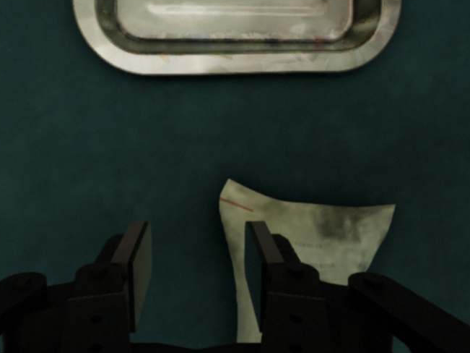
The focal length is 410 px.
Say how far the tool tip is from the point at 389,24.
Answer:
0.176m
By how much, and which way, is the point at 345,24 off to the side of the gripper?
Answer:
right 0.089m
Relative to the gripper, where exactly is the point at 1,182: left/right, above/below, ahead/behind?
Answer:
left 0.115m, up 0.001m, forward 0.092m
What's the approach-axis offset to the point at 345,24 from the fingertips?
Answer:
0.120m
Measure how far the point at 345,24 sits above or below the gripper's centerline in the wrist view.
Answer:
up 0.093m
